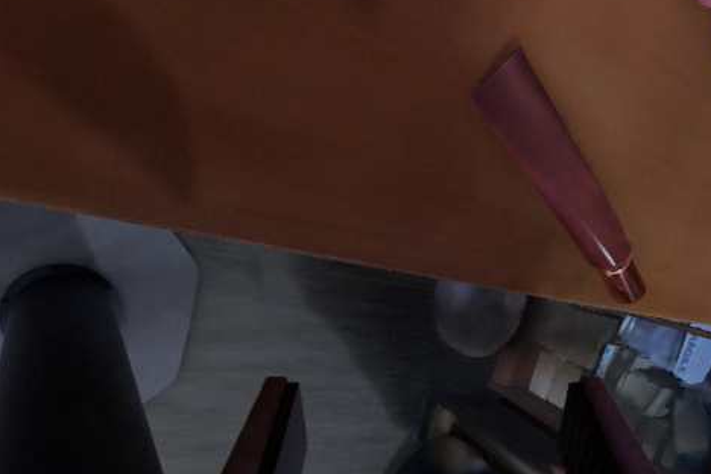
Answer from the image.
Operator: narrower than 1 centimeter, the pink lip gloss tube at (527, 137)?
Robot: No.
